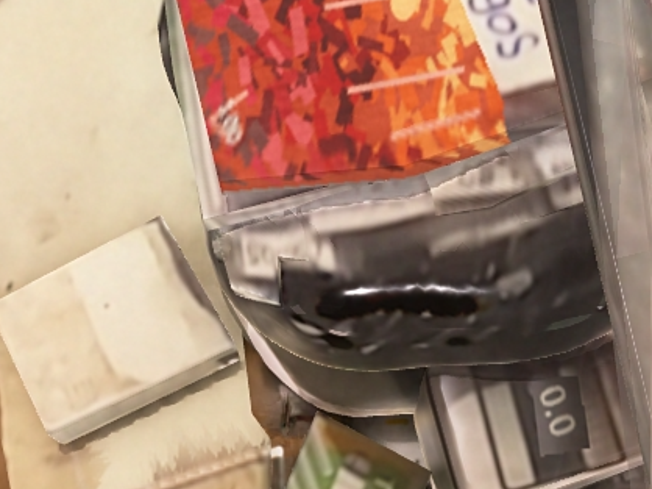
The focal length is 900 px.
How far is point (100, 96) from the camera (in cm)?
54.4
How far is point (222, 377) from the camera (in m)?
0.50
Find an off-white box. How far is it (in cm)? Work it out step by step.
Position in the image: (138, 299)
Endpoints: (20, 377), (202, 286)
Apparent span = √((202 - 20)² + (377 - 286)²) = 203 px
Physical span ≈ 10.5 cm
Depth = focal length · physical span / apparent span = 900 · 10.5 / 203 = 46.6 cm
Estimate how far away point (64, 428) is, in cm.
46.1
